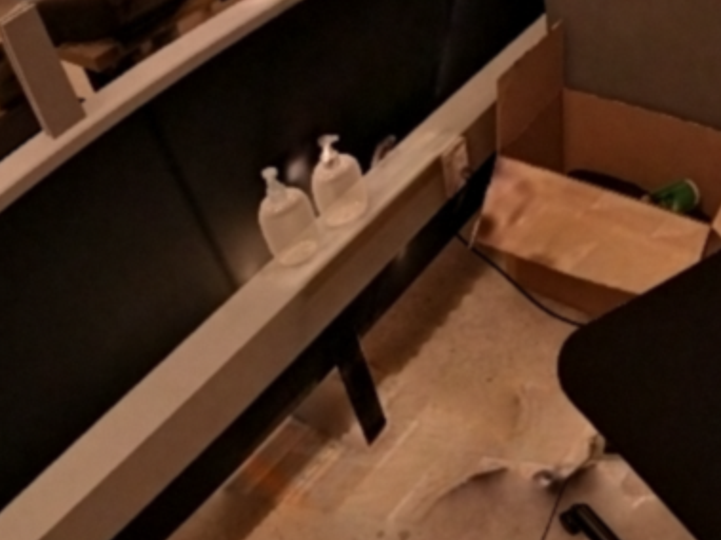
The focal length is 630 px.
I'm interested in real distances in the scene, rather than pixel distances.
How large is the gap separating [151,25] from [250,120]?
1.344 ft

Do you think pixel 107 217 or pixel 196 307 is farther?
pixel 196 307

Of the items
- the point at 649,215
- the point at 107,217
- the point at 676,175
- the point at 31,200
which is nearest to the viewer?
the point at 31,200

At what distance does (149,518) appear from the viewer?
102.7 centimetres

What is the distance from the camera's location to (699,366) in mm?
495

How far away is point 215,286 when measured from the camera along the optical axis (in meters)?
0.951

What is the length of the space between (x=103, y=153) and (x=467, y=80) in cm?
80.6

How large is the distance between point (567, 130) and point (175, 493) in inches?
43.85

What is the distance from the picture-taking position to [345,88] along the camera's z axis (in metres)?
1.001

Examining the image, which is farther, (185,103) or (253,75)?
(253,75)

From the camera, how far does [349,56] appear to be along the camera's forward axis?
3.210ft

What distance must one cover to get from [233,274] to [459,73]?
2.063ft

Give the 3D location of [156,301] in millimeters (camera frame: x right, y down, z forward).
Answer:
(-290, 47, 872)

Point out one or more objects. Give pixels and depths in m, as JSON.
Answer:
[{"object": "pump bottle", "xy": [345, 196], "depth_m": 0.999}]

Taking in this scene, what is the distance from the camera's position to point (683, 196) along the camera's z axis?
1.154 meters

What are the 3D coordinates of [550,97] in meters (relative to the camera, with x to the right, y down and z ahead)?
(0.402, -0.358, 1.257)

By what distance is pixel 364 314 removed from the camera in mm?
1296

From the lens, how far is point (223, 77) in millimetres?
812
